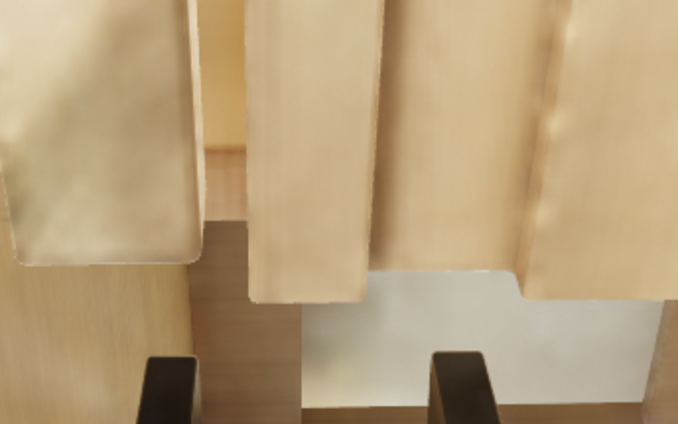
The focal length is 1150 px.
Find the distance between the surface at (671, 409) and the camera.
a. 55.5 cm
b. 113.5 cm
b. 113.5 cm
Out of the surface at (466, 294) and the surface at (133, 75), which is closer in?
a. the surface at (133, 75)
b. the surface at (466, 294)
a. the surface at (133, 75)
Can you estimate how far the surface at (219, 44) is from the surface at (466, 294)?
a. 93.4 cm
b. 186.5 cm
a. 93.4 cm
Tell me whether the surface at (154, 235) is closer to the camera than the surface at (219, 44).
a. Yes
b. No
a. Yes
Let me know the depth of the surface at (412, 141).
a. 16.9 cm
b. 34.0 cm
a. 16.9 cm
